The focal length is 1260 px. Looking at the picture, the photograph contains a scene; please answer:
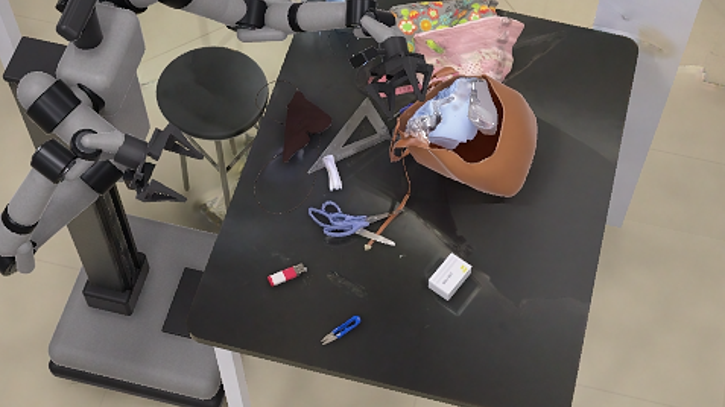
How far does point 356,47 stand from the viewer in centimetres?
298.9

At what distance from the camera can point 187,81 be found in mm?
3351

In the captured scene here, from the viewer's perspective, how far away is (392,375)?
2.567m

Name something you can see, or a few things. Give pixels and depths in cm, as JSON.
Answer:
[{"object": "dark round stool", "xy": [210, 110], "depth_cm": 330.2}, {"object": "translucent grey set square", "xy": [341, 152], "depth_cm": 283.7}, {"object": "periwinkle blue handled scissors", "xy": [357, 225], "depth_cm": 271.7}]

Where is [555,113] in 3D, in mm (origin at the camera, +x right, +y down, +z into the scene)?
(444, -208, 2894)

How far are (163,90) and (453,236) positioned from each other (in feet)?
3.320

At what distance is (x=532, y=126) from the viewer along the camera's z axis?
8.892ft

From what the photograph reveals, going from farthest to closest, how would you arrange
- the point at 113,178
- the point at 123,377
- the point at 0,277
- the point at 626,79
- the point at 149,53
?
1. the point at 149,53
2. the point at 0,277
3. the point at 123,377
4. the point at 626,79
5. the point at 113,178

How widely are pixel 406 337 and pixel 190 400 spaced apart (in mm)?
1008

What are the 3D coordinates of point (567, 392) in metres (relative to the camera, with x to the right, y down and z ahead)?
(0.414, 0.382, 2.547)

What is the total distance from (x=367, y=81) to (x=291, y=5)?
1.087 feet

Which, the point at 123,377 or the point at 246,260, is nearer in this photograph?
the point at 246,260

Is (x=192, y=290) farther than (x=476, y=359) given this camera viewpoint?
Yes

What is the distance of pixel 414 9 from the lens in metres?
2.980

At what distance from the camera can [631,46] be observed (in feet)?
9.816

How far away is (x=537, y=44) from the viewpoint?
299.4cm

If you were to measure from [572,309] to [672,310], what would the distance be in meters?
1.123

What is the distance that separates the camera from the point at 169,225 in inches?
141.29
